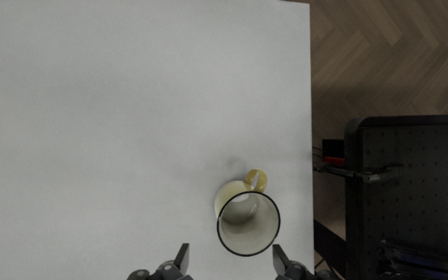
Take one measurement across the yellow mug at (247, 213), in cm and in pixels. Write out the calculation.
Actual span: about 9.1 cm
Edge pixels: (217, 224), (275, 204)
Span in pixels = sqrt((275 - 217)^2 + (224 - 204)^2) = 61 px
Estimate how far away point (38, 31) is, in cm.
27.1
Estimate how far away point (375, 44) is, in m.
1.239
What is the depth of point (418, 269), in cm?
27.7
